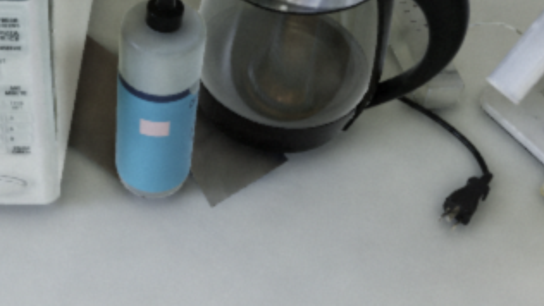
Which is closer to the camera if you compare the blue dish soap bottle at (148, 88) and the surface at (398, 83)? Answer: the blue dish soap bottle at (148, 88)
Tell me the distance from the viewpoint to the surface at (243, 189). Answer: roughly 0.772 meters
Between the surface at (353, 191) and the blue dish soap bottle at (148, 88), how far is it? Answer: roughly 0.235 meters
Give an estimate of the distance between the surface at (59, 157) and the surface at (493, 244). Answer: roughly 0.371 meters
Quick one: depth of the surface at (59, 157)? Answer: roughly 0.697 meters
From the camera, how far is the surface at (493, 244)? Answer: roughly 0.778 meters
Can you tell if the surface at (353, 191) is more than 0.6 meters away from the camera? Answer: yep
